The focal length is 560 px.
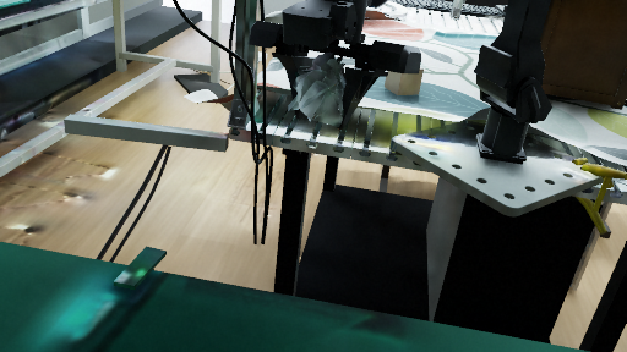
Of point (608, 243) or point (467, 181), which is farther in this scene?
point (608, 243)

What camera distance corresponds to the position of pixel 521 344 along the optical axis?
525mm

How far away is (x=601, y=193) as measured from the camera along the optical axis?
775 mm

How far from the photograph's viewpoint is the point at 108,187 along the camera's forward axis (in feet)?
6.764

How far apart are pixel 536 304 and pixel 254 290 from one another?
937 millimetres

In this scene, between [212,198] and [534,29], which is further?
[212,198]

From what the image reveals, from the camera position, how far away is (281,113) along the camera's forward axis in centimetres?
91.5

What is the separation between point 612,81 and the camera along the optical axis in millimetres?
1097

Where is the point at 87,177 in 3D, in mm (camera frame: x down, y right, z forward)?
(7, -854, 2109)

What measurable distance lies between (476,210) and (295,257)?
0.410 m

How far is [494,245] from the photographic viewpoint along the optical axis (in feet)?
4.018

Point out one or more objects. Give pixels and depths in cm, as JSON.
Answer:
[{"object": "yellow clamp", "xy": [594, 210], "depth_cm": 78.9}, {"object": "crumpled paper", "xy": [320, 94], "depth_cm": 58.6}]

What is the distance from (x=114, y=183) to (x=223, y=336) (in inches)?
68.11

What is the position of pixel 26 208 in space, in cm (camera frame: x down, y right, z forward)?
(11.0, -97.2, 188.8)

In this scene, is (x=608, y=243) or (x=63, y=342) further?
(x=608, y=243)

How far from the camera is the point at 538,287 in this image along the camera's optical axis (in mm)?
1255

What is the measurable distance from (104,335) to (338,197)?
4.767 ft

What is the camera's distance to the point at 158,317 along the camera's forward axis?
0.510m
